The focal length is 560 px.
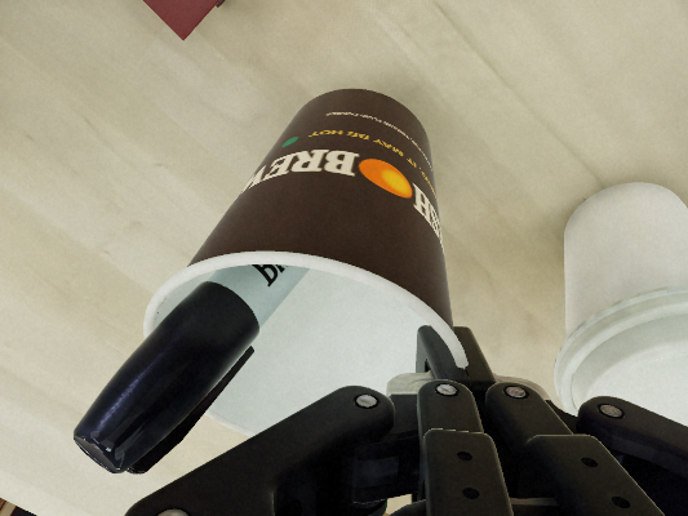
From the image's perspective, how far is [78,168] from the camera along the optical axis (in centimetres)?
28.9

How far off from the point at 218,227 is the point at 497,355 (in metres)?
0.230

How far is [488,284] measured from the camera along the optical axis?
11.81 inches

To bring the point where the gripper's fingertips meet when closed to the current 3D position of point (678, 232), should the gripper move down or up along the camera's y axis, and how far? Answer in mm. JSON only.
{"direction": "up", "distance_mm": 39}

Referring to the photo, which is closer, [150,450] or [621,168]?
[150,450]

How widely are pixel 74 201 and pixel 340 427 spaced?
10.03 inches

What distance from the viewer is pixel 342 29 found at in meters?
0.226

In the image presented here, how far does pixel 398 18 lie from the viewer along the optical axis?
0.220 m

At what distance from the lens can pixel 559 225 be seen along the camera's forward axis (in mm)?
270

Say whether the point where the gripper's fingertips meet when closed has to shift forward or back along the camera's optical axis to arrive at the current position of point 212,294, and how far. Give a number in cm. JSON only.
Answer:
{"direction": "back", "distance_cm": 2.1}

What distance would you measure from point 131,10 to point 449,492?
23.0 centimetres

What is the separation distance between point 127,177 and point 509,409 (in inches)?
9.41

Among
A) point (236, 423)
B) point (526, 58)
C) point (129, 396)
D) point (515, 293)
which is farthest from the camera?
point (515, 293)

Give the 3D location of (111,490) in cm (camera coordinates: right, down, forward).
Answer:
(-22.3, 22.3, 52.9)

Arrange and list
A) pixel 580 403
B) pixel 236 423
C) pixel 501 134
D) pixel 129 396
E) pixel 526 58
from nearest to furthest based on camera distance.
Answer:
pixel 129 396 < pixel 236 423 < pixel 580 403 < pixel 526 58 < pixel 501 134

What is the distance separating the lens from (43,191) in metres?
0.303

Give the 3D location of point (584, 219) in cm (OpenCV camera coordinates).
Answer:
(10.7, -1.7, 25.0)

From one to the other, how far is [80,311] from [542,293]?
0.288m

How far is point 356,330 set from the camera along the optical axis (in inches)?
8.18

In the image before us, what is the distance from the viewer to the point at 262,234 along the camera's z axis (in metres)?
0.135

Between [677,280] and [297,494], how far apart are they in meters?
0.155

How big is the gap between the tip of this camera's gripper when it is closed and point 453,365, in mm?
29

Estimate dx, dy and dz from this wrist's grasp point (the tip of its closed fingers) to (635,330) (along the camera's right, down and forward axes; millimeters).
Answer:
(66, -6, 15)

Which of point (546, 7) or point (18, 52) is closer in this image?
point (546, 7)

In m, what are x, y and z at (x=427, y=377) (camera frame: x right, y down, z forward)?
(0.021, 0.030, 0.139)

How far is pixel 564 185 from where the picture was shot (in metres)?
0.256

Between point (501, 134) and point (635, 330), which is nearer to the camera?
point (635, 330)
